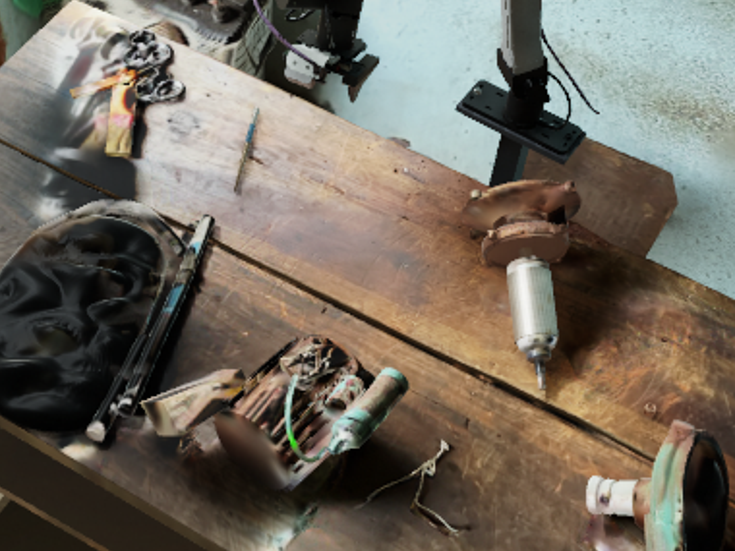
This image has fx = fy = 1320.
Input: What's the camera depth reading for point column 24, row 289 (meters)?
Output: That's 1.93 metres.
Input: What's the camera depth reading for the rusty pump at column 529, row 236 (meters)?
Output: That's 1.95 metres.
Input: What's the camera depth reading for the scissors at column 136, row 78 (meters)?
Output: That's 2.26 metres.
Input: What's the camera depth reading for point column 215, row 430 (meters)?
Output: That's 1.79 metres.
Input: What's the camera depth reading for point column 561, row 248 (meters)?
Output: That's 2.02 metres.
